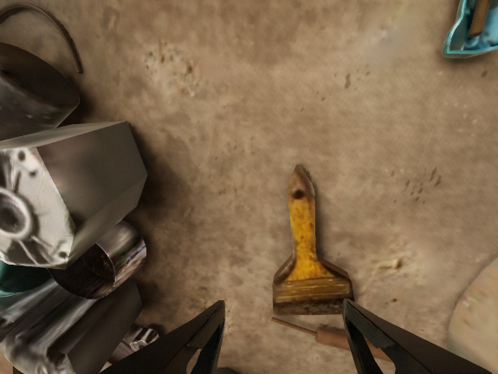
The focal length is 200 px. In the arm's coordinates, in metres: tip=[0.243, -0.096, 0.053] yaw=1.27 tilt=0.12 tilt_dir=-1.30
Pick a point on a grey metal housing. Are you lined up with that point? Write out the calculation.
Grey metal housing: at (74, 211)
Where the gripper would land: (290, 242)
Gap right in the picture ≈ -0.160 m
Gap up in the picture ≈ 0.063 m
Picture right, in the arm's axes = (cos(yaw), sin(yaw)) = (cos(1.27), sin(1.27)) = (0.296, 0.955)
Picture up, in the arm's axes = (-sin(yaw), cos(yaw)) = (-0.955, 0.296)
Move = gap right × picture right + gap up × picture up = -0.160 × (0.296, 0.955) + 0.063 × (-0.955, 0.296) = (-0.108, -0.134) m
Goal = tip + move = (0.243, -0.096) + (-0.108, -0.134) = (0.135, -0.230) m
Distance to move = √((-0.108)² + (-0.134)²) = 0.172 m
Lined up (within 0.02 m)? 0.172 ≥ 0.02, so no
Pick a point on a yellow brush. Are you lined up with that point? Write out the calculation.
Yellow brush: at (312, 273)
Where the gripper would land: (290, 242)
Gap right in the picture ≈ 0.027 m
Gap up in the picture ≈ -0.032 m
Picture right, in the arm's axes = (cos(yaw), sin(yaw)) = (cos(1.27), sin(1.27)) = (0.296, 0.955)
Picture up, in the arm's axes = (-sin(yaw), cos(yaw)) = (-0.955, 0.296)
Move = gap right × picture right + gap up × picture up = 0.027 × (0.296, 0.955) + (-0.032) × (-0.955, 0.296) = (0.039, 0.016) m
Goal = tip + move = (0.243, -0.096) + (0.039, 0.016) = (0.282, -0.080) m
Distance to move = √(0.039² + 0.016²) = 0.042 m
Lined up (within 0.02 m)? 0.042 ≥ 0.02, so no
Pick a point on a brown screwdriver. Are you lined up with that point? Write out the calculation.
Brown screwdriver: at (331, 336)
Where the gripper would land: (290, 242)
Gap right in the picture ≈ 0.055 m
Gap up in the picture ≈ -0.120 m
Picture right, in the arm's axes = (cos(yaw), sin(yaw)) = (cos(1.27), sin(1.27)) = (0.296, 0.955)
Picture up, in the arm's axes = (-sin(yaw), cos(yaw)) = (-0.955, 0.296)
Move = gap right × picture right + gap up × picture up = 0.055 × (0.296, 0.955) + (-0.120) × (-0.955, 0.296) = (0.131, 0.017) m
Goal = tip + move = (0.243, -0.096) + (0.131, 0.017) = (0.374, -0.079) m
Distance to move = √(0.131² + 0.017²) = 0.132 m
Lined up (within 0.02 m)? 0.132 ≥ 0.02, so no
